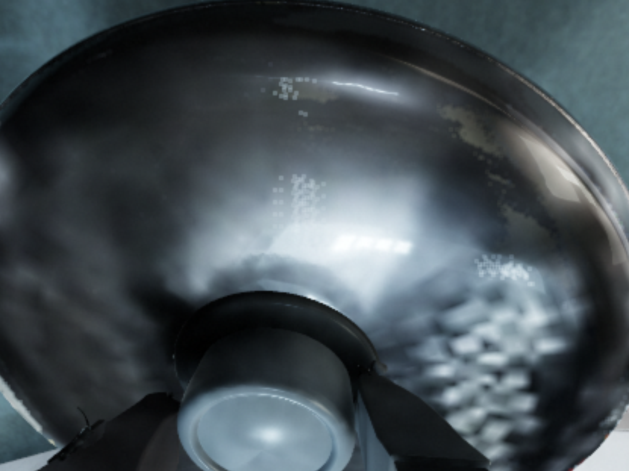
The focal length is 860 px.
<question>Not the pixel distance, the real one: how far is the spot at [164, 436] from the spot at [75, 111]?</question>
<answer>1.9 inches</answer>
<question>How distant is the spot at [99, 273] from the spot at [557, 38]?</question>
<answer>4.7 inches</answer>
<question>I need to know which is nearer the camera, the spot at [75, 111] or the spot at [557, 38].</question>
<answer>The spot at [75, 111]</answer>
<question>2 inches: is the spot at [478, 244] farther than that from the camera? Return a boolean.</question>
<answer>True</answer>
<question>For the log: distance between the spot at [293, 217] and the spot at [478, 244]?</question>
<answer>1.0 inches</answer>
